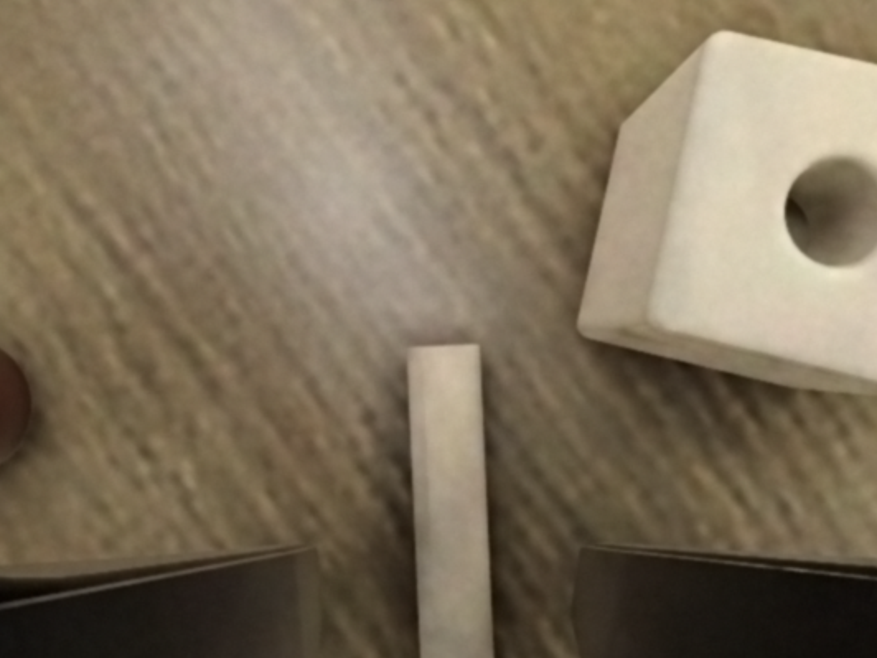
Which side of the fingers is the spot at x=788, y=474 on, and how far over? Answer: right: 0.044 m
Which side of the fingers is the spot at x=17, y=139 on, and how far over? Answer: left: 0.055 m
distance from fingertips to the spot at x=440, y=4? Answer: 0.072 m
